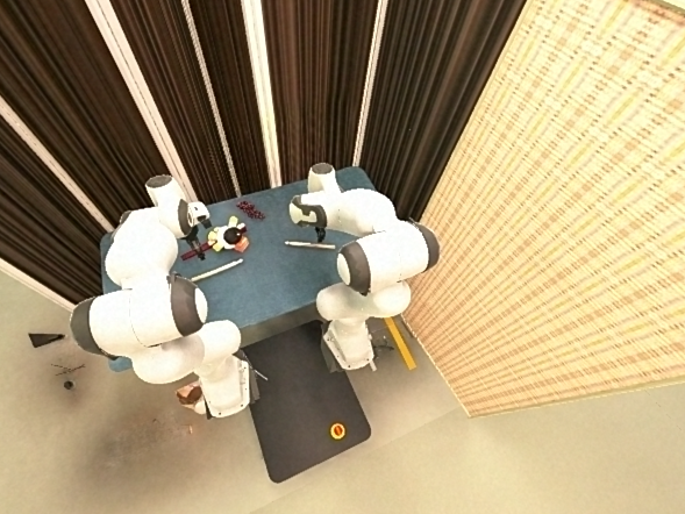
**Question:** Which is the more distant of the point at (273, 368) and the point at (391, 279)?
**Answer:** point at (273, 368)

**Question:** Which is the more distant of the point at (195, 309) and the point at (330, 422)?
**Answer:** point at (330, 422)

**Question:** Which is the more distant of the point at (322, 219) and the point at (120, 327)?
**Answer:** point at (322, 219)

**Question:** Find the depth of the point at (136, 243). Answer in inches. Round it.
**Answer:** 20

